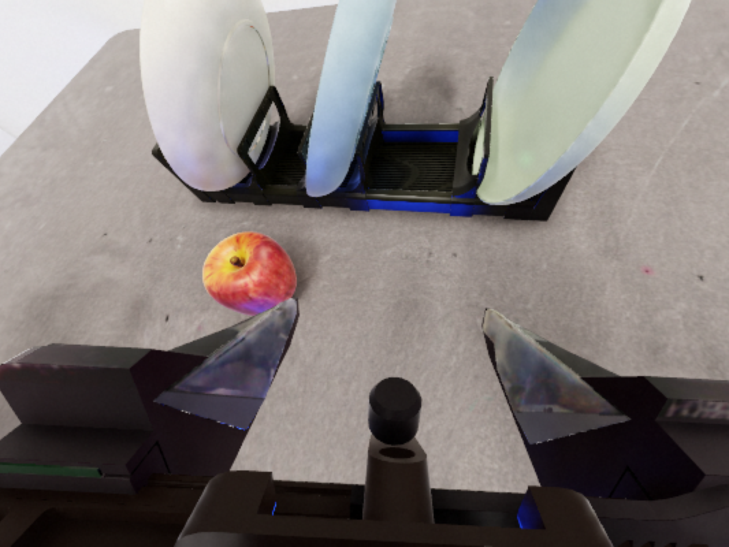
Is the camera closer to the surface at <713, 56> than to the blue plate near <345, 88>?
no

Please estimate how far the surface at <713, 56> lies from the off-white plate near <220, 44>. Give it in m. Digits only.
0.529

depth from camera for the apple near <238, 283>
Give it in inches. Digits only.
9.4

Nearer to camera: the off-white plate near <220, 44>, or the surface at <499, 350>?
surface at <499, 350>

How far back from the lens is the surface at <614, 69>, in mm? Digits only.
167

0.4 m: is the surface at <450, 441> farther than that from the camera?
no

